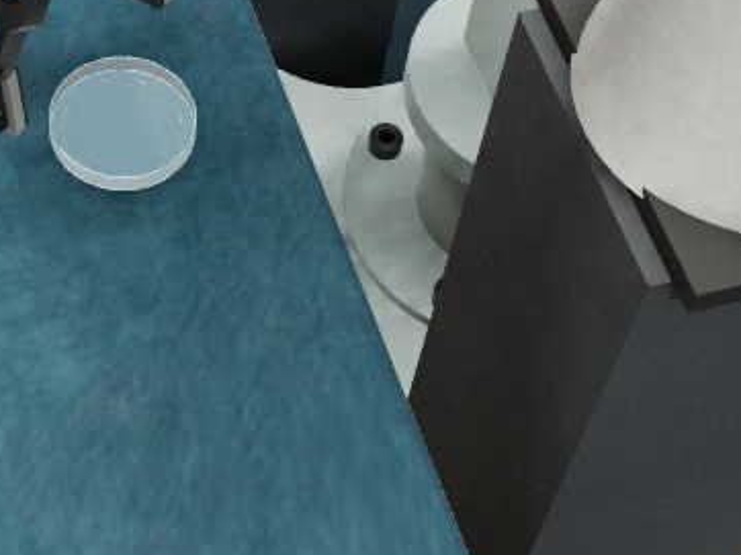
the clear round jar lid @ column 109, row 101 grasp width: 0.060 meters
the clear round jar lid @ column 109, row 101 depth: 0.878 meters
